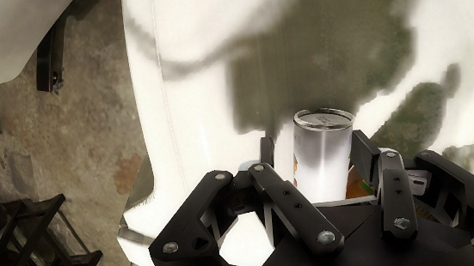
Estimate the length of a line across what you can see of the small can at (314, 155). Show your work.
Real size ≈ 3.8 cm
Endpoints: (293, 155), (349, 156)
Size in the image = √((349 − 293)² + (156 − 155)²) = 56 px
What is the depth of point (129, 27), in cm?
17.5
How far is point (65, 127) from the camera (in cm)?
92.4
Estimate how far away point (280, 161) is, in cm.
18.8
